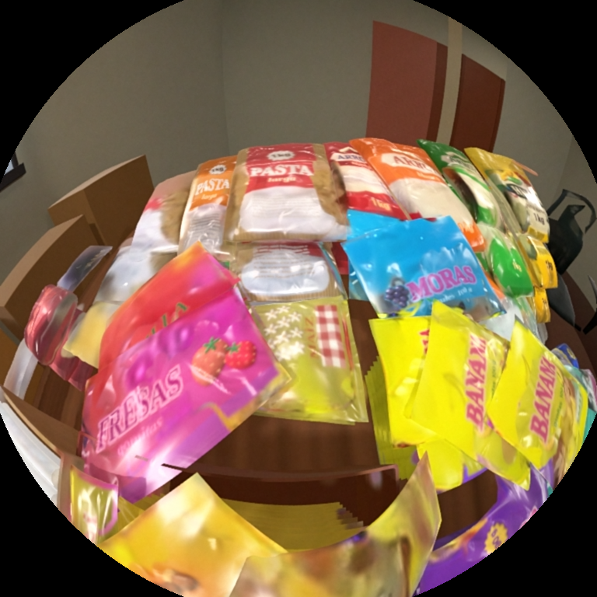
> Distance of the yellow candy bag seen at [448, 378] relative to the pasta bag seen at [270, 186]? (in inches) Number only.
11.4
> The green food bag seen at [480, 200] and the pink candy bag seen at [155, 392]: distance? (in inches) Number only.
17.6
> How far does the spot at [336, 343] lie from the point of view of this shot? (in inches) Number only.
7.1
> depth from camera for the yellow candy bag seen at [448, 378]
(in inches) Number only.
4.2
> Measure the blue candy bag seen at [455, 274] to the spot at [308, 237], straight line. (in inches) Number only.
6.3
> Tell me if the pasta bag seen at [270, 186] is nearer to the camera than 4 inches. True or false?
false
